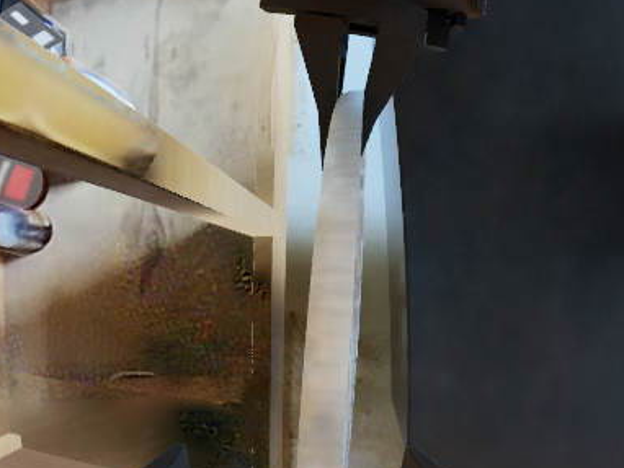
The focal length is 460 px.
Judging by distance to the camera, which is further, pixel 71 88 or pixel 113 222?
pixel 113 222

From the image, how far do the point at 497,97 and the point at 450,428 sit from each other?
0.294m

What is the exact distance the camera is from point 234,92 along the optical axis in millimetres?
571

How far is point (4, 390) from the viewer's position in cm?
57.2

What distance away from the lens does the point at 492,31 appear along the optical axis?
1.247 feet

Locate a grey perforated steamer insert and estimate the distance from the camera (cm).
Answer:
(330, 405), 11.2 cm

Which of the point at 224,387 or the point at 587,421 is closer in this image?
the point at 587,421

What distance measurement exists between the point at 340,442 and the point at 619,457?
0.400 m

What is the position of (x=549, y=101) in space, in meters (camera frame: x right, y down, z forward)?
(0.217, -0.125, 0.370)

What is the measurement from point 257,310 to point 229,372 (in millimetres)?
90

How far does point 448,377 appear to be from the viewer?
1.179 feet

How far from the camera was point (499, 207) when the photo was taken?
1.204 ft

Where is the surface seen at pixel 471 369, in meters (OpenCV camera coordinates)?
(0.136, 0.112, 0.358)

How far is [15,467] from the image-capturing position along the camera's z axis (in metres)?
0.492

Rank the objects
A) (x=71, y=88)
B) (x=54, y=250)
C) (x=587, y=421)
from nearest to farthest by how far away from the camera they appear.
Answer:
(x=71, y=88), (x=587, y=421), (x=54, y=250)

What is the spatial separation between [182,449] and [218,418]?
1.612 feet

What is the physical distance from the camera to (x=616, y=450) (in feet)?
1.098

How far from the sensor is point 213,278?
55.3 cm
